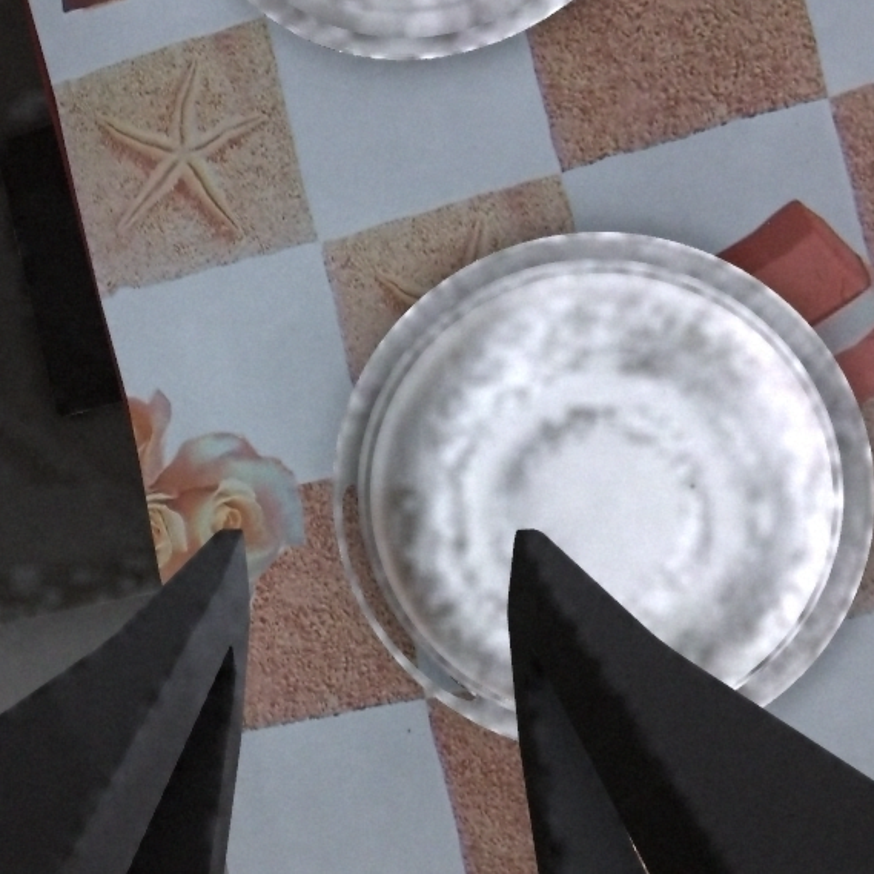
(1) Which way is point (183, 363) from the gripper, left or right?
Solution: Left.
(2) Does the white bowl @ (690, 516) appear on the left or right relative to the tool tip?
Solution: Right.
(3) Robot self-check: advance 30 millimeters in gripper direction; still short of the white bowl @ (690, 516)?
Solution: Yes.
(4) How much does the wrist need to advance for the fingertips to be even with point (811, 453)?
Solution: About 82 millimeters.
